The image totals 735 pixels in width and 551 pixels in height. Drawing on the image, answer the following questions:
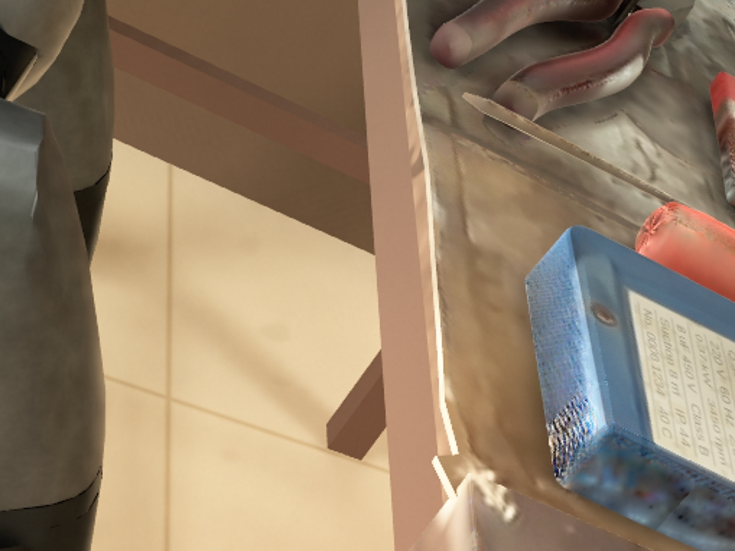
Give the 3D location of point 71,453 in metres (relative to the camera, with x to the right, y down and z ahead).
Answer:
(-0.121, 0.073, 0.901)

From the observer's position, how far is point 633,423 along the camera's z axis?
0.58 m

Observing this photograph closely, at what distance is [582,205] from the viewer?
0.71 meters

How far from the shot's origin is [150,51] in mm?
1772

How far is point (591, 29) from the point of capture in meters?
0.83

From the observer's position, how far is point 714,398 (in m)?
0.61

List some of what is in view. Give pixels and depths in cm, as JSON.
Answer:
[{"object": "blue terminal box lid", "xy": [712, 380], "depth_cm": 62.1}, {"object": "red handled pliers", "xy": [610, 68], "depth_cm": 76.7}]

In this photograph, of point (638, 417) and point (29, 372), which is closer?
point (638, 417)

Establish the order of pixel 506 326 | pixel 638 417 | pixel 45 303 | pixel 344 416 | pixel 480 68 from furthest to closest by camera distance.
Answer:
1. pixel 344 416
2. pixel 45 303
3. pixel 480 68
4. pixel 506 326
5. pixel 638 417

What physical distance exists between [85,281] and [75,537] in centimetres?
11.5

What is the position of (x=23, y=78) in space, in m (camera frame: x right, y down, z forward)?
(-0.143, -0.082, 0.916)

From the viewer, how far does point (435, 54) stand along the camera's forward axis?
0.74 m

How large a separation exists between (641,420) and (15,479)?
387 mm

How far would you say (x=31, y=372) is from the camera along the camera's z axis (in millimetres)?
868

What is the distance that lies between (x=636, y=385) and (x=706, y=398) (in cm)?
2.8

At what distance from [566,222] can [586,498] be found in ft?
0.46

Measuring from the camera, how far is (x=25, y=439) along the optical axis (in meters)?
0.89

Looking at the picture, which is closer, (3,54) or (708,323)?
(708,323)
